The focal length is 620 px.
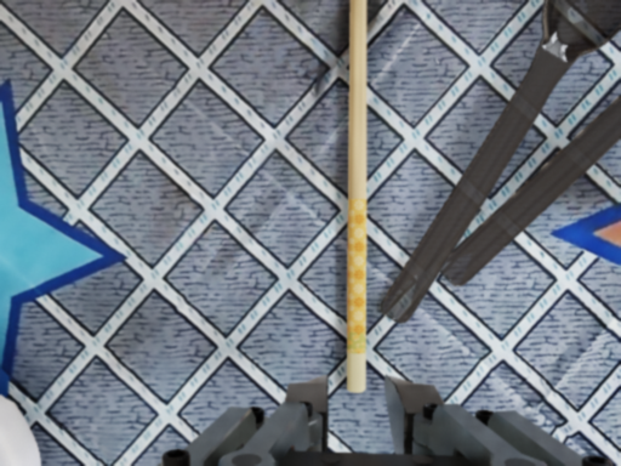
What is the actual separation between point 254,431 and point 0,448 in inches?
6.30

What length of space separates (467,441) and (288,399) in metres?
0.061

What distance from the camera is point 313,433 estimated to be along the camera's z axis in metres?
0.159

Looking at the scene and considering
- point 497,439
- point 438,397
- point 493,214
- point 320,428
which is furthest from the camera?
point 493,214

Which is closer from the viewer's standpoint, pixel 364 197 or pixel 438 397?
pixel 438 397

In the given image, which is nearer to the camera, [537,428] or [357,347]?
[537,428]

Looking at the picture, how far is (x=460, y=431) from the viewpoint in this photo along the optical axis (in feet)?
0.453

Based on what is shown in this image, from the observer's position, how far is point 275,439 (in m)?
0.130

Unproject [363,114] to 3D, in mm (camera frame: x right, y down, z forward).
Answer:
(22, -49, 257)

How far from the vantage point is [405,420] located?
17.0cm

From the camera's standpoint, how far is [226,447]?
13.2 cm

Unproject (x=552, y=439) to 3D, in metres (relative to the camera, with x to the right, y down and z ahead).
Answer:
(0.051, 0.043, 0.130)

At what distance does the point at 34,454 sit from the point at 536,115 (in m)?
0.257

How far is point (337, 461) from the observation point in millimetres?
133

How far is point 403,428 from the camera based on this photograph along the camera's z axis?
0.565ft

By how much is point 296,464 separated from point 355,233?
138mm

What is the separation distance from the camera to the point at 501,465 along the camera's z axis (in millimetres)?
118
